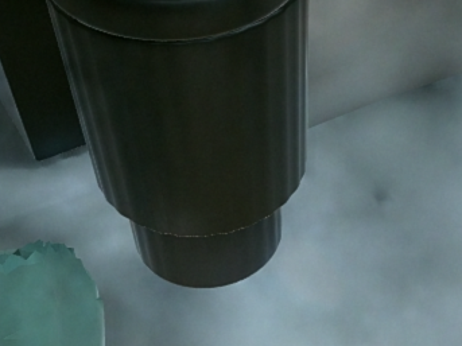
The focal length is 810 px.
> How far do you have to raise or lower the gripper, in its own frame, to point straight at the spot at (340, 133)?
up by 0.8 centimeters
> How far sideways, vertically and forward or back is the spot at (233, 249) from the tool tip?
left by 0.6 centimeters / up by 0.4 centimeters / forward by 0.9 centimeters
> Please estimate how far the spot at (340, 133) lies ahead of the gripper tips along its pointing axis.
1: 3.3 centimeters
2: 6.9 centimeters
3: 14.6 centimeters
2
